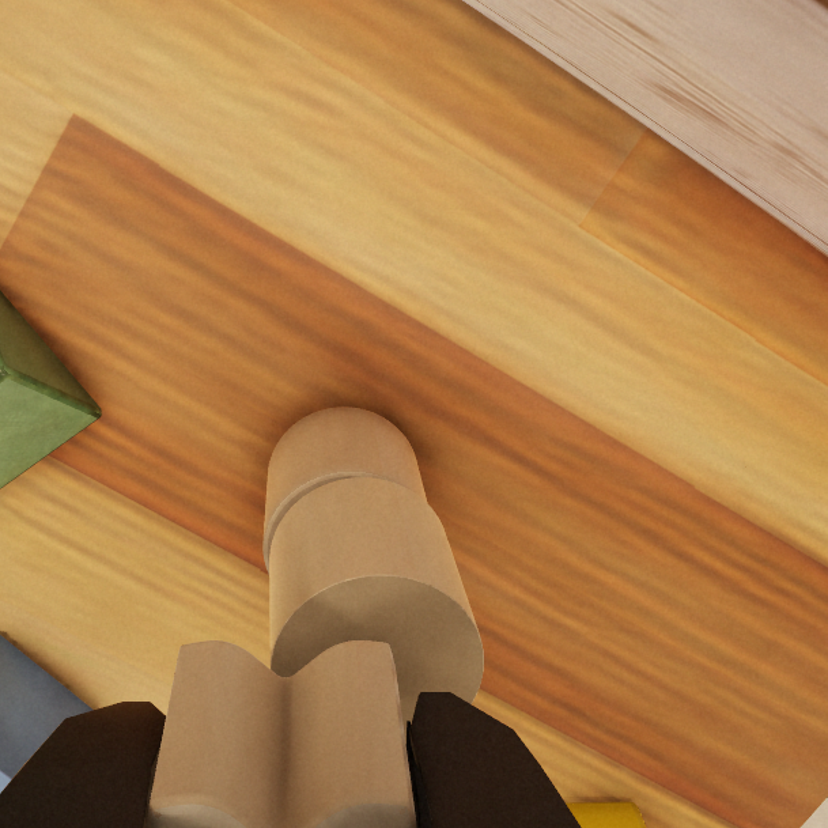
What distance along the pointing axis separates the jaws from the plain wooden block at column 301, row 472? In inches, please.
2.3 in

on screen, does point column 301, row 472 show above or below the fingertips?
above

